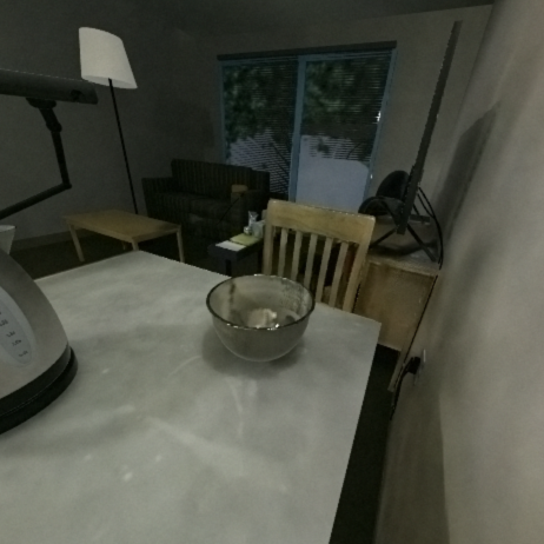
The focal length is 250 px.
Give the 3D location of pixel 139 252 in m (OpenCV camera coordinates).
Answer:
(-0.395, -0.052, 0.805)

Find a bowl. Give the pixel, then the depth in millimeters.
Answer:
[285, 305], 468 millimeters

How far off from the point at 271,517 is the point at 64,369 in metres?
0.317

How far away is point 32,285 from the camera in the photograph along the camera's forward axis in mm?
322

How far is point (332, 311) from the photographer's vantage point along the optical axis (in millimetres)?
538

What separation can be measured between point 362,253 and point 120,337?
740 mm

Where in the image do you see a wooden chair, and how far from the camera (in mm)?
(363,230), 850 mm

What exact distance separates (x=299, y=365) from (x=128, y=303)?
38.3 cm

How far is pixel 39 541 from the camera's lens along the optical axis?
212mm

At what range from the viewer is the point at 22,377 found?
295 mm

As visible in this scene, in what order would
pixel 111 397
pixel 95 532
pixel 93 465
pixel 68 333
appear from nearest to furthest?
pixel 95 532 < pixel 93 465 < pixel 111 397 < pixel 68 333

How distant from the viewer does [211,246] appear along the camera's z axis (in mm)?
1392

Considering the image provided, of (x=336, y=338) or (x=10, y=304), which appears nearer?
(x=10, y=304)

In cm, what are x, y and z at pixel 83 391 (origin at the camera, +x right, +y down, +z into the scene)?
(-24.6, 16.2, 34.5)

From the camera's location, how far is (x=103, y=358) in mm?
400

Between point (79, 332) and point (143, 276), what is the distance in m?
0.226

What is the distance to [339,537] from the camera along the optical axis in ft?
2.359

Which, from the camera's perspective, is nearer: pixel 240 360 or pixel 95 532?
pixel 95 532

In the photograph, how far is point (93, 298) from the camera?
0.556 m
